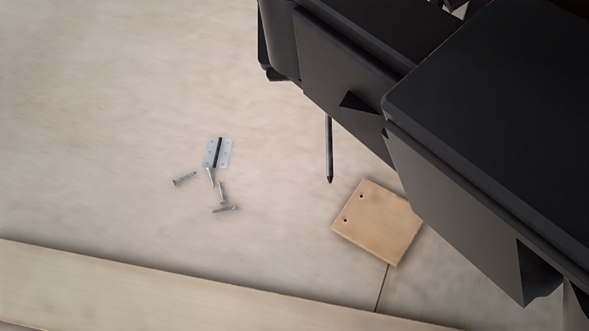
Estimate depth: the spot at pixel (36, 32).
A) 23.2 inches
B) 11.7 inches
C) 32.7 inches
D) 16.5 inches
Answer: C) 32.7 inches
Compute the depth of the small tan wood block near (380, 212) in camera coordinates.
A) 12.2 inches
B) 25.4 inches
Answer: B) 25.4 inches
Between the spot at pixel (189, 277) and the spot at pixel (87, 70), what's closest to the camera?
A) the spot at pixel (189, 277)
B) the spot at pixel (87, 70)
Answer: A) the spot at pixel (189, 277)
Can you tell if the spot at pixel (458, 72) is more than 20 inches away from the camera?
A) Yes
B) No
Answer: B) No
the depth at the small hinge near (214, 162)?
A) 27.6 inches
B) 17.1 inches
C) 72.0 inches
D) 44.6 inches
Answer: A) 27.6 inches
How far is the spot at pixel (283, 241) from me, looking through this camera?
A) 105.0 inches
B) 25.7 inches
C) 65.7 inches
D) 41.1 inches
Answer: B) 25.7 inches
For the log: distance between the small tan wood block near (380, 212) and the spot at pixel (283, 241)?
A) 4.2 inches
B) 6.3 inches
Answer: A) 4.2 inches
Estimate the distance from the camera to the spot at pixel (69, 324).
A) 17.3 inches
B) 35.2 inches
C) 50.2 inches
D) 24.7 inches
Answer: D) 24.7 inches
